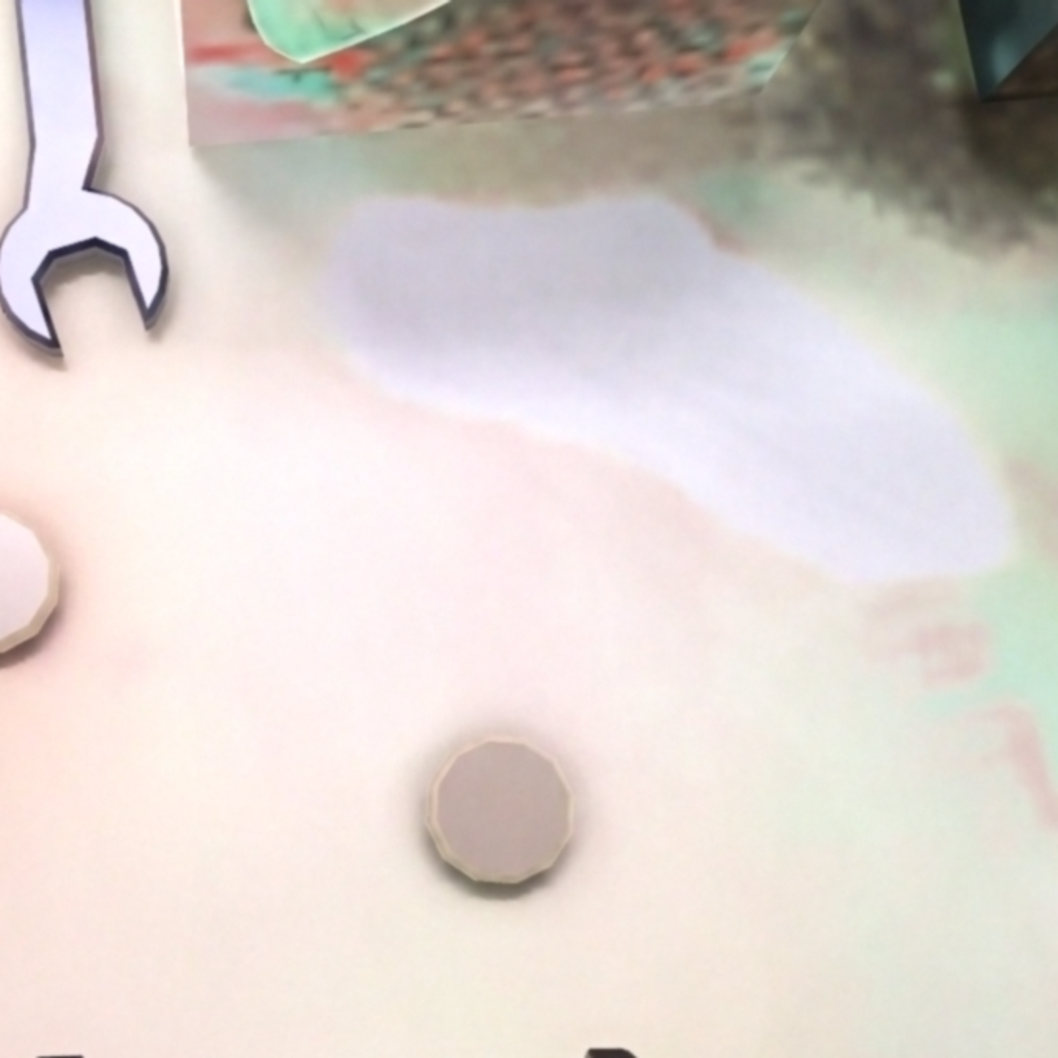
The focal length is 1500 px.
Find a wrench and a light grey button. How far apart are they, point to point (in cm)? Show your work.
Wrench: pixel (73, 143), depth ≈ 17.6 cm
Light grey button: pixel (498, 814), depth ≈ 16.3 cm
Offset in the image plane ≈ 9.1 cm
Depth offset = 17.6 − 16.3 = 1.3 cm
Straight-line distance = √(offset in the image plane² + depth offset²) = √(9.1² + 1.3²) = 9.2 cm
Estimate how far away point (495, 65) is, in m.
0.170
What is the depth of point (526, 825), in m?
0.163
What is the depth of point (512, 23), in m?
0.162
